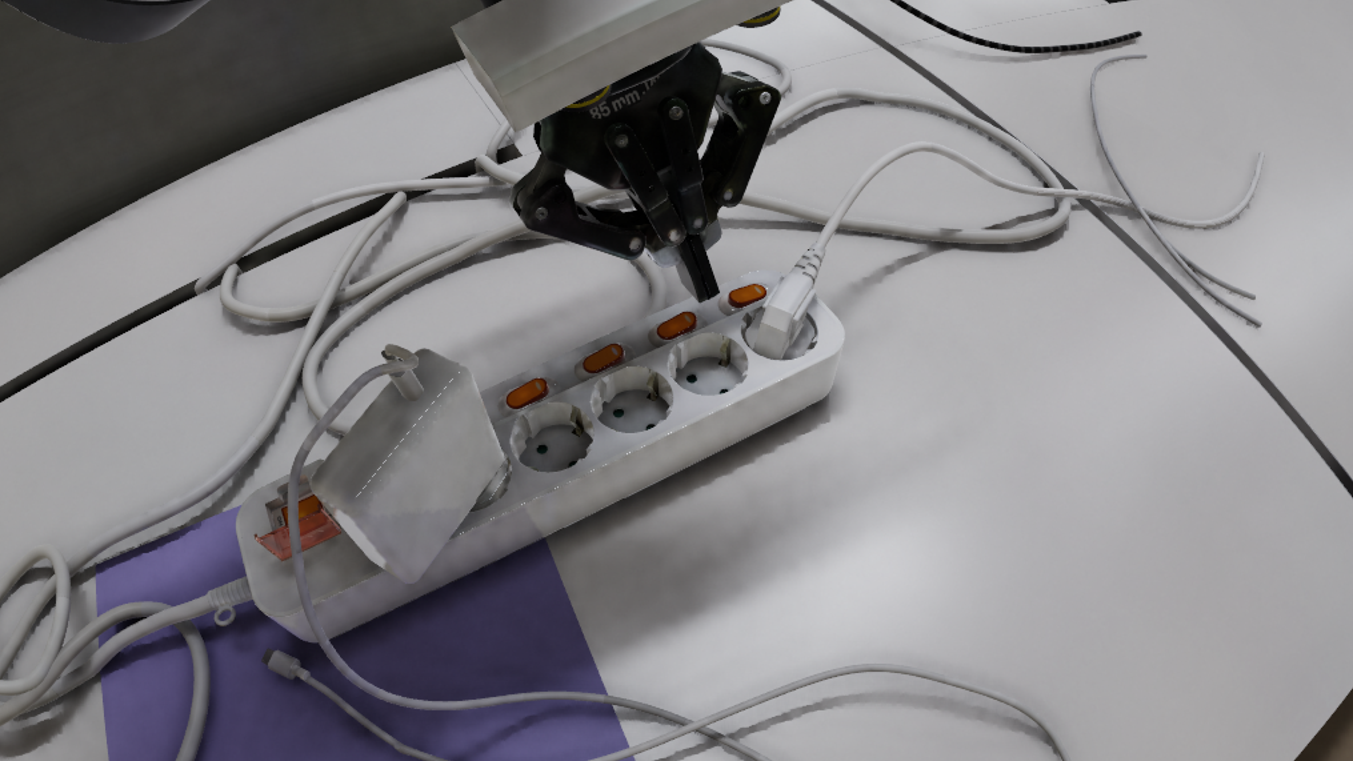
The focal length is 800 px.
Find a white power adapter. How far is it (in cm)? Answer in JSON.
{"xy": [391, 469], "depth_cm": 27.9}
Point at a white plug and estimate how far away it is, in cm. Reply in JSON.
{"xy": [791, 293], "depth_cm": 37.7}
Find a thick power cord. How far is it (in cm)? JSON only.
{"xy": [377, 281], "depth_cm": 49.1}
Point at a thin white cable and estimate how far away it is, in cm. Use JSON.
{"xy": [276, 661], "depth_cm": 35.2}
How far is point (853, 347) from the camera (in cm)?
43.3
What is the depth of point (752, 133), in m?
0.326
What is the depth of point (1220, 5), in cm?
68.1
